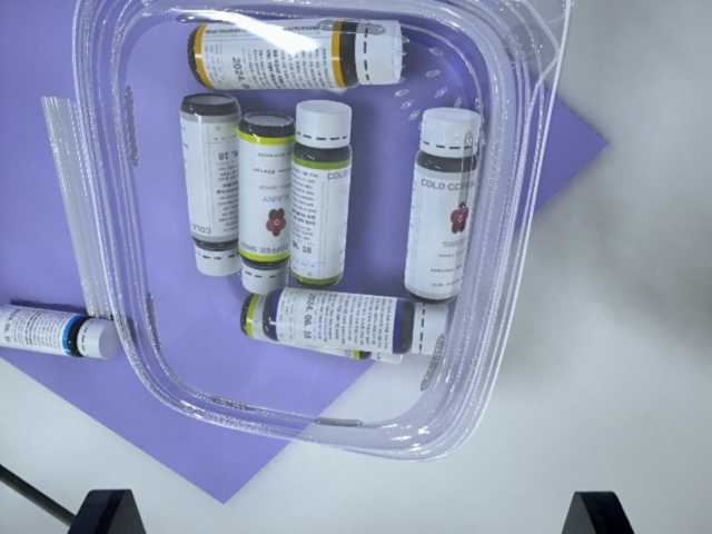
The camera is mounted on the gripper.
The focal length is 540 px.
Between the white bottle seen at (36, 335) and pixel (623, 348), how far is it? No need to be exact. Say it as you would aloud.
thirty centimetres
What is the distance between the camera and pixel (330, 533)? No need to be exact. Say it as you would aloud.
thirty-six centimetres
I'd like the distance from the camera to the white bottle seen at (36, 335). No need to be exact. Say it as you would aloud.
thirty centimetres
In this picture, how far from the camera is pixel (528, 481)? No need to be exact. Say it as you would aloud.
thirty centimetres
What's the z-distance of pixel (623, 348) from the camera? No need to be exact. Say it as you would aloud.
twenty-five centimetres
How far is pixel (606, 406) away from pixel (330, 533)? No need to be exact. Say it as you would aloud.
twenty centimetres
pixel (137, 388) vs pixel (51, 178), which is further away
pixel (137, 388)
